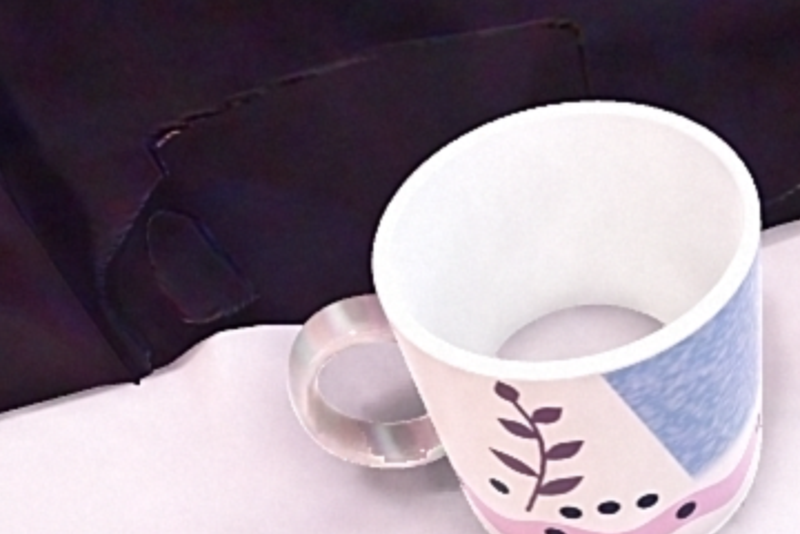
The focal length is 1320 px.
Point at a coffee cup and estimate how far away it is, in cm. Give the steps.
Location: (572, 219)
Endpoints: (471, 507), (683, 118)
Apparent size = √((683 - 471)² + (507 - 118)²) = 443 px
Physical size ≈ 10.2 cm
Depth = focal length · physical size / apparent size = 1320 · 10.2 / 443 = 30.4 cm
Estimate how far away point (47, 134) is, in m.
0.348
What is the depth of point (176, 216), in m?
0.369
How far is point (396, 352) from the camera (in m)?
0.346
